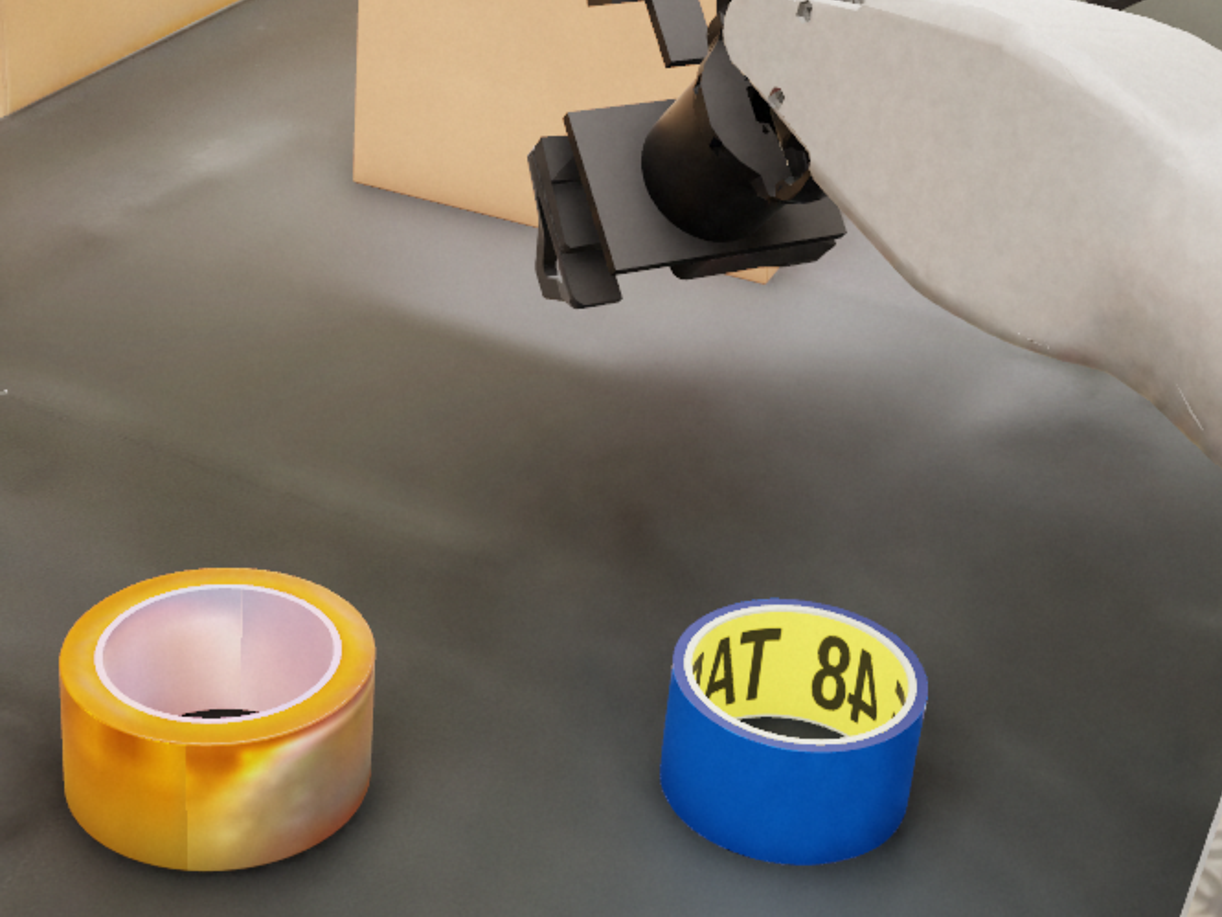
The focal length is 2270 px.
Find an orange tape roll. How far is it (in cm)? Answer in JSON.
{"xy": [111, 656], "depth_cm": 76.1}
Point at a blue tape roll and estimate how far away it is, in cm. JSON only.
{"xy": [866, 671], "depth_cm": 81.9}
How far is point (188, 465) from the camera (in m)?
0.95
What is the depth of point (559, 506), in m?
0.96
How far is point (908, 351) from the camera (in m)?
1.11
